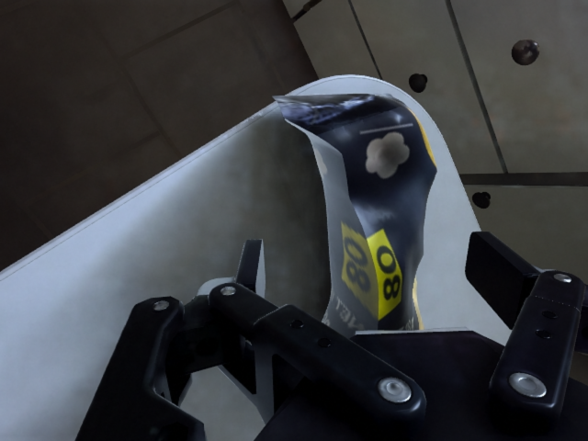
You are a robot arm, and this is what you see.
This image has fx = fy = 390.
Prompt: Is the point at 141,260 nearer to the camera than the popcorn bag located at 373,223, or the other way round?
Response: The popcorn bag located at 373,223

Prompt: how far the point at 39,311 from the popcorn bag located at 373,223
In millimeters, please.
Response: 132mm

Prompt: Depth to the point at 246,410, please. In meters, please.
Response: 0.197m

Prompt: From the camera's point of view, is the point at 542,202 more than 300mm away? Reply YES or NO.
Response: YES

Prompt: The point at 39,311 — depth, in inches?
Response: 5.9in

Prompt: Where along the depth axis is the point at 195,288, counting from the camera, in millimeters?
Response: 179mm

